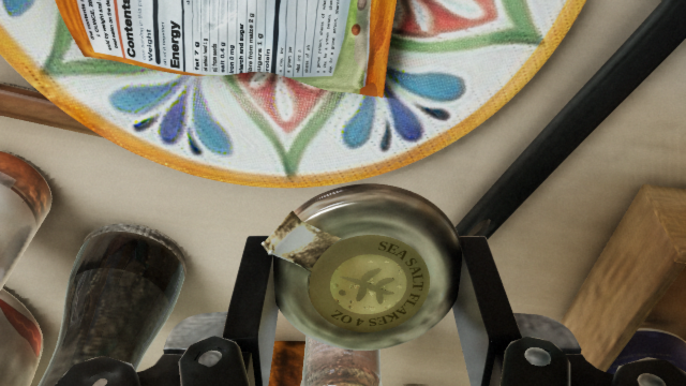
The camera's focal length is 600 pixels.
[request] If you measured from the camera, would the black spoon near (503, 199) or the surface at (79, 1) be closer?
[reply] the surface at (79, 1)
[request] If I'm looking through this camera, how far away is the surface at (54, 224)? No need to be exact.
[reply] 14 in
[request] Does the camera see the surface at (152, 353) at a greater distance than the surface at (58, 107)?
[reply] yes
